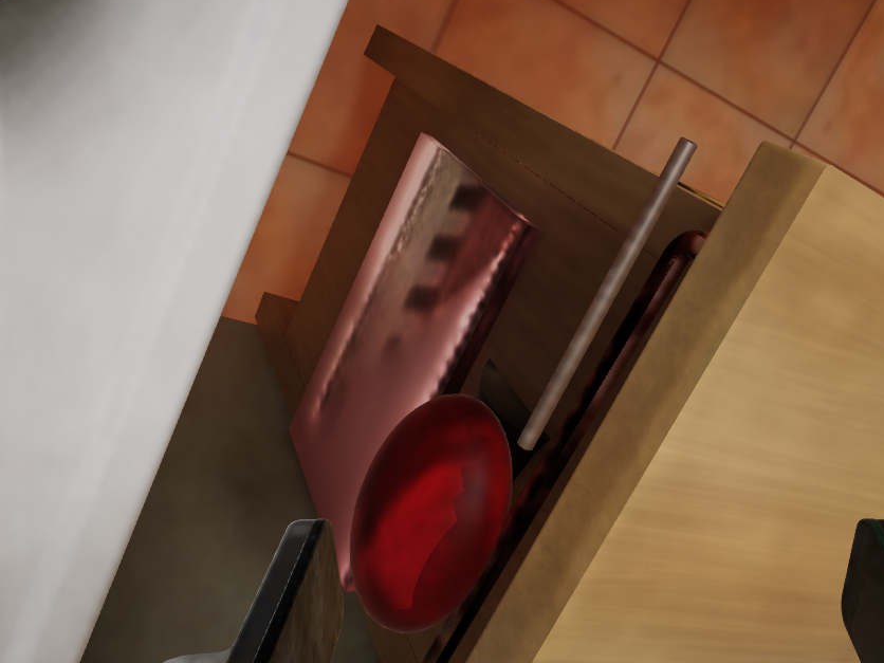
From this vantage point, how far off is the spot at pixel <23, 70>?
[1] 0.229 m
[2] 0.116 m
[1] 0.229 m
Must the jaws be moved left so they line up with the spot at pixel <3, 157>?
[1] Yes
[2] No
[1] Yes
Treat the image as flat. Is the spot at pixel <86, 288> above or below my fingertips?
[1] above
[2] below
[1] above
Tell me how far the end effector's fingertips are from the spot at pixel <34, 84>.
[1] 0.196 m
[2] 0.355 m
[1] 0.196 m
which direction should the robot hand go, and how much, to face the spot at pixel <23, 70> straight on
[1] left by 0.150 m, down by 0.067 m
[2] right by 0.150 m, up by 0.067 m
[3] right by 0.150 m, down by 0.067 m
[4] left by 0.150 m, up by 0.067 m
[4] left by 0.150 m, up by 0.067 m
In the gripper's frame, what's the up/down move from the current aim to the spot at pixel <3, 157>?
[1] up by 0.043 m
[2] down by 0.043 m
[1] up by 0.043 m
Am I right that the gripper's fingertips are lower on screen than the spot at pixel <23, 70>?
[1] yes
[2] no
[1] yes
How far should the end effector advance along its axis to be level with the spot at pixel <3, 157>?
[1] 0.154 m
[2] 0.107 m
[2] 0.107 m
